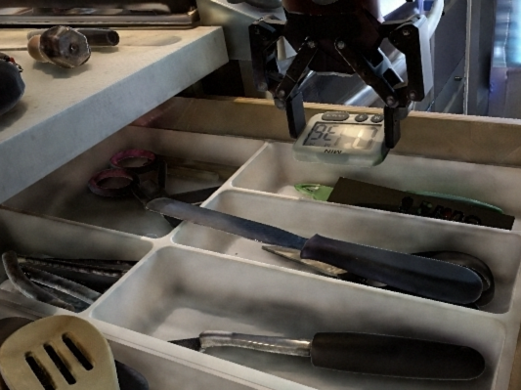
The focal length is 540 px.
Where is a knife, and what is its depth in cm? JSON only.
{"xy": [398, 273], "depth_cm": 39.1}
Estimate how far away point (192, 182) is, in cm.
61.3
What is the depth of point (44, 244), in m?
0.519
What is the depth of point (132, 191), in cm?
59.3
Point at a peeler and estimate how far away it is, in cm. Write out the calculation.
Location: (400, 358)
Edges: (199, 336), (485, 365)
Size in pixels = sqrt((485 - 199)^2 + (365 - 336)^2) = 287 px
Physical size ≈ 19.6 cm
Distance = focal length * physical size / size in pixels = 540 * 19.6 / 287 = 36.9 cm
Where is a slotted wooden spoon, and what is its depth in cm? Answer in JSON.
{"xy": [11, 365], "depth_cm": 32.2}
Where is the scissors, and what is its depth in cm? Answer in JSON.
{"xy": [146, 189], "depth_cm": 59.1}
